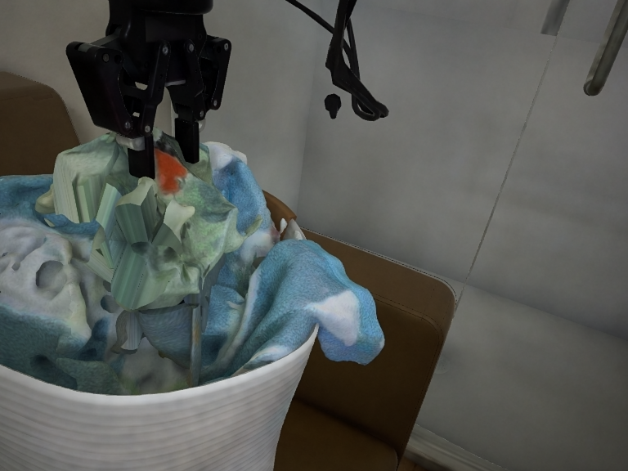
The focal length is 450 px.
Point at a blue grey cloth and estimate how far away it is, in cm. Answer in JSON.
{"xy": [159, 326], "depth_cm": 33.9}
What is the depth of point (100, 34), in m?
0.85
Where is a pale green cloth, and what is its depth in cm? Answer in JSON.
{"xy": [154, 261], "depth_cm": 34.8}
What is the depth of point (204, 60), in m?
0.39
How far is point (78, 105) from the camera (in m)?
0.85
